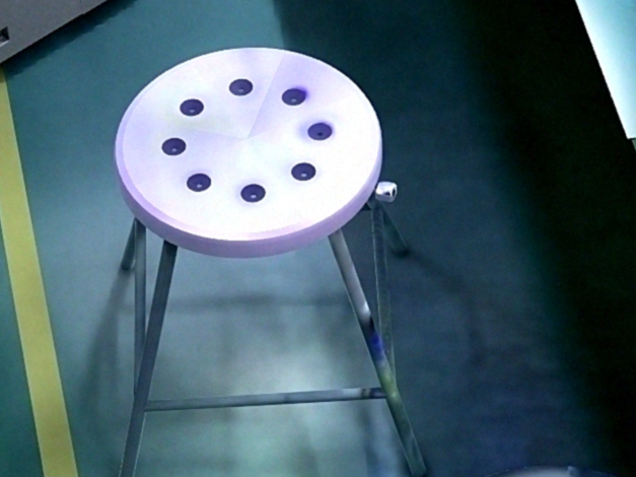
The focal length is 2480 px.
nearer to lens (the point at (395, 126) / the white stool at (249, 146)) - The white stool at (249, 146).
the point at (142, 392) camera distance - 9.8 feet.
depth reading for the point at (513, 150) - 11.3 feet.
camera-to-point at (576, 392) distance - 10.4 feet.
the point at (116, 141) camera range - 9.5 feet.
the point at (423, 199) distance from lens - 11.1 feet.
